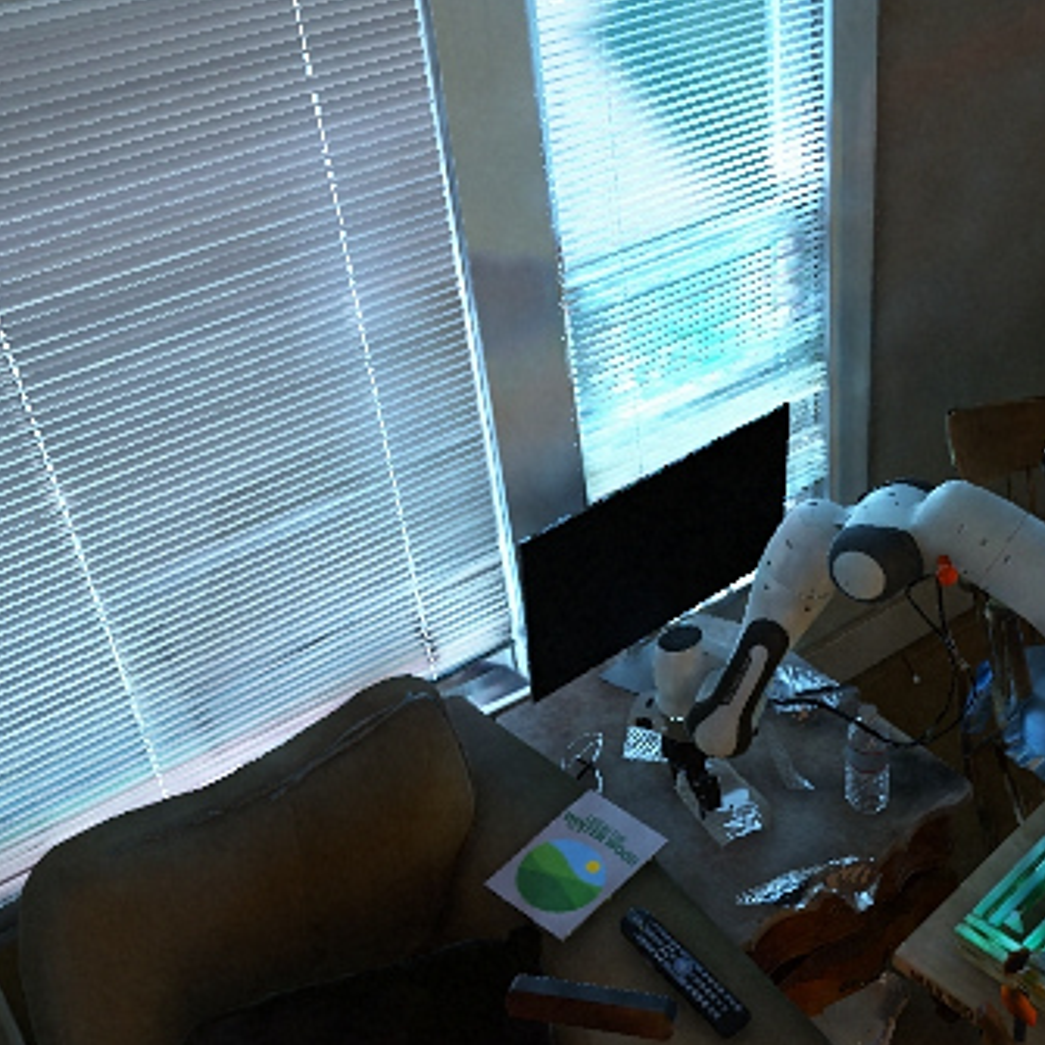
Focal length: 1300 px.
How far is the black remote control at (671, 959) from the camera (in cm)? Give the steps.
Physical size ≈ 20.8 cm
Edges: (625, 914), (740, 1028)
Size in pixels = sqrt((740 - 625)^2 + (1028 - 914)^2) = 162 px
Depth = focal length * physical size / size in pixels = 1300 * 20.8 / 162 = 166.9 cm
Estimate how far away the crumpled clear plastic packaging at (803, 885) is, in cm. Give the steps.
Physical size ≈ 18.2 cm
Edges: (755, 885), (879, 885)
Size in pixels = 879 - 755 = 124 px
Depth = focal length * physical size / size in pixels = 1300 * 18.2 / 124 = 190.8 cm
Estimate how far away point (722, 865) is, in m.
2.015
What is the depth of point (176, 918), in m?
1.762
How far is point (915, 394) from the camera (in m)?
2.864
